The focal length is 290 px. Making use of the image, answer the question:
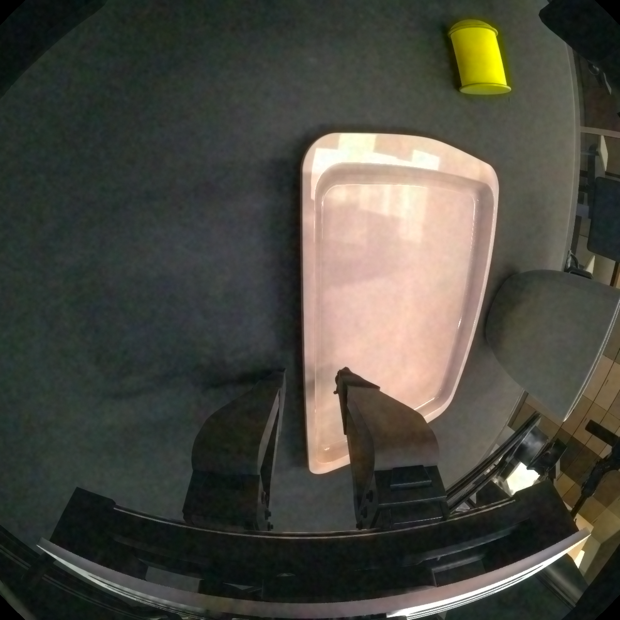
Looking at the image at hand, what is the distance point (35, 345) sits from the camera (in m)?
0.088

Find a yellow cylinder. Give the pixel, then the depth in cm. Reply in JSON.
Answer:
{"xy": [470, 49], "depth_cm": 9.9}

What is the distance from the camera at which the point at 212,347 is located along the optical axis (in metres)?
0.130

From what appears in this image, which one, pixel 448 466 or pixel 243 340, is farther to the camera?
pixel 448 466

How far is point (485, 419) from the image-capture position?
1.174 feet

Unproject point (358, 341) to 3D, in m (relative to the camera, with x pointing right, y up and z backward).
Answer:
(0.028, -0.018, -0.165)

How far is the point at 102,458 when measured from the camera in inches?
4.83

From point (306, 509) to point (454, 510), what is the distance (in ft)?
1.891

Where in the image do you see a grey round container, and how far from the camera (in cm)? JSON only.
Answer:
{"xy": [550, 356], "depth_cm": 16.0}

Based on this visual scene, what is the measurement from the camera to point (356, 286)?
150 mm

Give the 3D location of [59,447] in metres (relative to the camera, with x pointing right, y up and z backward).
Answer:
(-0.142, -0.078, -0.107)

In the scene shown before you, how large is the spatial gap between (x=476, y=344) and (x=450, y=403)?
0.071 meters

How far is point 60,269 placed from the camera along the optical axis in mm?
86

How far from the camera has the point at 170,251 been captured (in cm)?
10.6

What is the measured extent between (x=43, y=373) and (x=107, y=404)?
0.037 m

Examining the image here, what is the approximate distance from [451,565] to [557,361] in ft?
0.555

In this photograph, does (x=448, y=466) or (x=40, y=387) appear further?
(x=448, y=466)

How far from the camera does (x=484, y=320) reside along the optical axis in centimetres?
23.4

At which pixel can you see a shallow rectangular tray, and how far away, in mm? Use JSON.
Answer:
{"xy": [410, 319], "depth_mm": 178}
